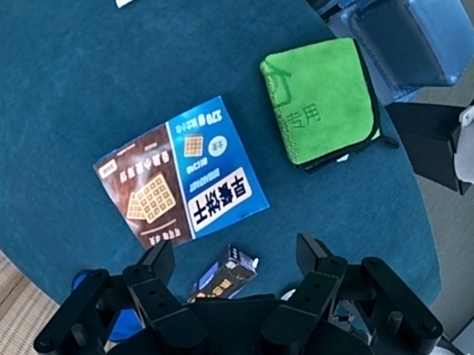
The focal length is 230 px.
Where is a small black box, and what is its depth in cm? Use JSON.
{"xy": [227, 270], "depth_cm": 31.1}
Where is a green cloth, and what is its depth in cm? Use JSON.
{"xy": [328, 104], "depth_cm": 25.4}
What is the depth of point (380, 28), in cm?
30.8
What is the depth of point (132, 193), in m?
0.243
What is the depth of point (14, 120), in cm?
23.8
